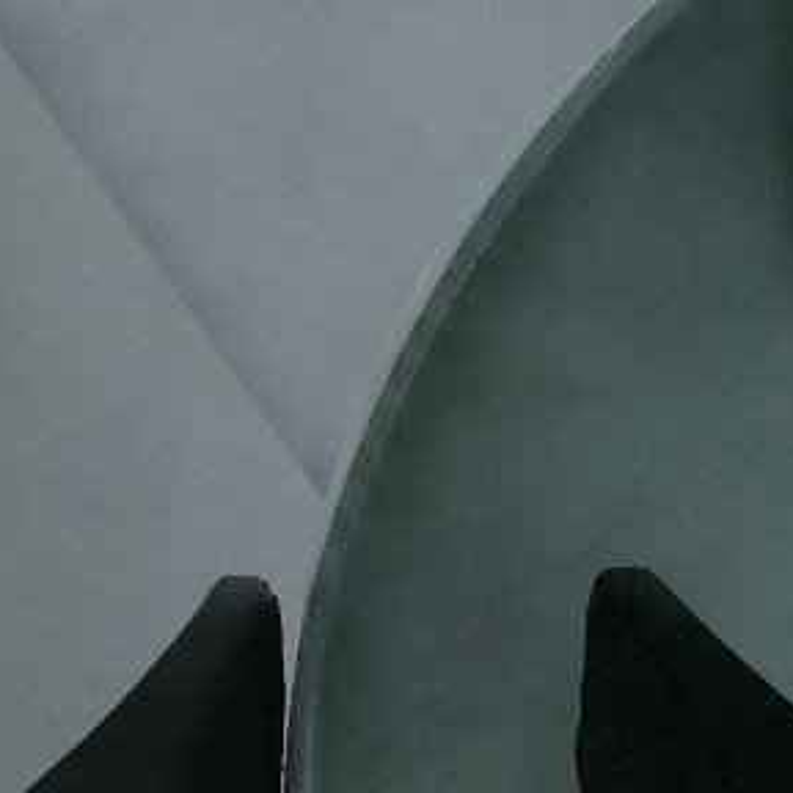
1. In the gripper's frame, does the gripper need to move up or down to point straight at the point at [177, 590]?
down
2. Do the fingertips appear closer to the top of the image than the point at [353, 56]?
no
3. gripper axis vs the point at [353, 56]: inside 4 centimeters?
yes
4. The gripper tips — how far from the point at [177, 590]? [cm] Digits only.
29.9
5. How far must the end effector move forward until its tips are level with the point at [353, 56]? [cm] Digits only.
41.8
